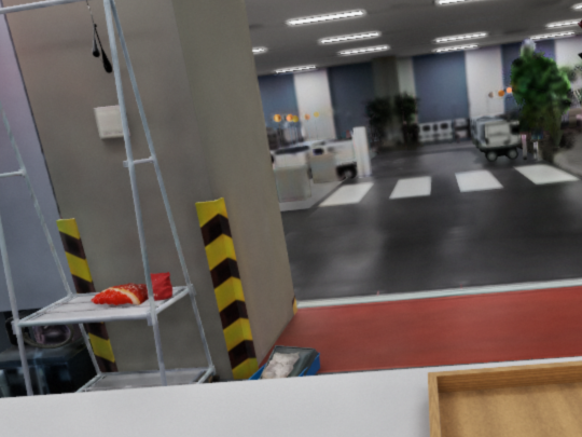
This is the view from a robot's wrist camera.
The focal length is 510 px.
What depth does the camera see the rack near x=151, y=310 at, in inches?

~76.2 in

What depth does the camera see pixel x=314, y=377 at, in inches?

~21.3 in

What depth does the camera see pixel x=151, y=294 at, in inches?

~76.1 in

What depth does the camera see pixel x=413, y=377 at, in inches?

~19.6 in

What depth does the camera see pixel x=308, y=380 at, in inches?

~21.1 in

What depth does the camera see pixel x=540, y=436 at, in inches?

~14.1 in

